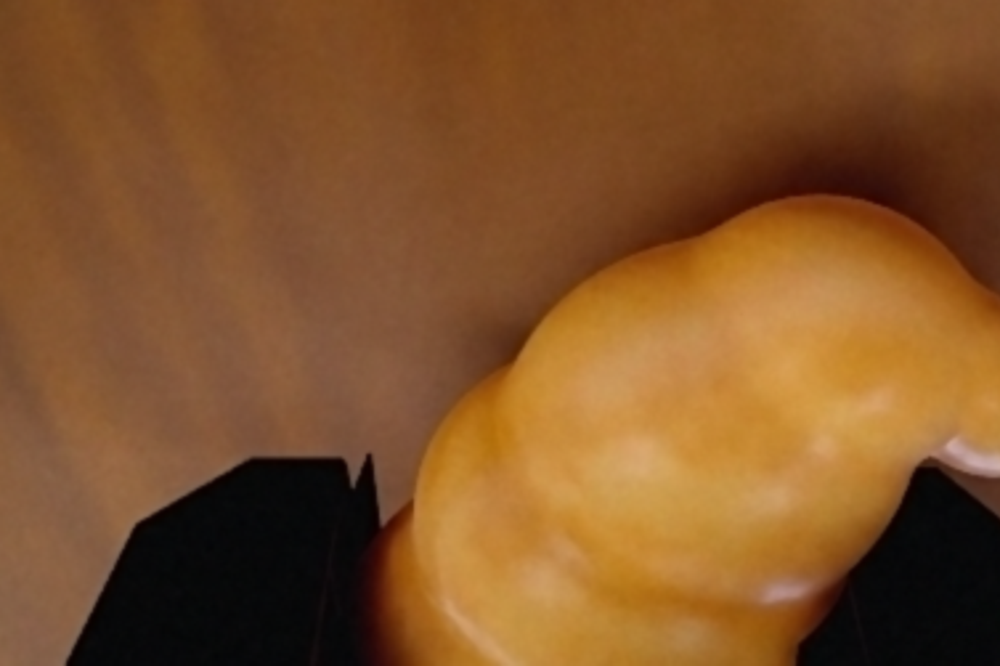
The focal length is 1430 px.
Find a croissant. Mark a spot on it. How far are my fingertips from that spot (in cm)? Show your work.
Where the fingertips would meet: pixel (587, 562), depth ~ 10.0 cm
Croissant: pixel (741, 449), depth ~ 7.2 cm
Forward = object depth - fingertip depth = 7.2 - 10.0 = -2.8 cm
Right of the fingertips ~ 0.8 cm
Down from the fingertips ~ -1.2 cm
Total distance = sqrt(forward**2 + right**2 + down**2) = sqrt((-2.8)**2 + 0.8**2 + (-1.2)**2) = 3.1 cm
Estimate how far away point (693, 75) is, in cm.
9.6
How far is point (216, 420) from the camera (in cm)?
11.8
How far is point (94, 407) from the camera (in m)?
0.117
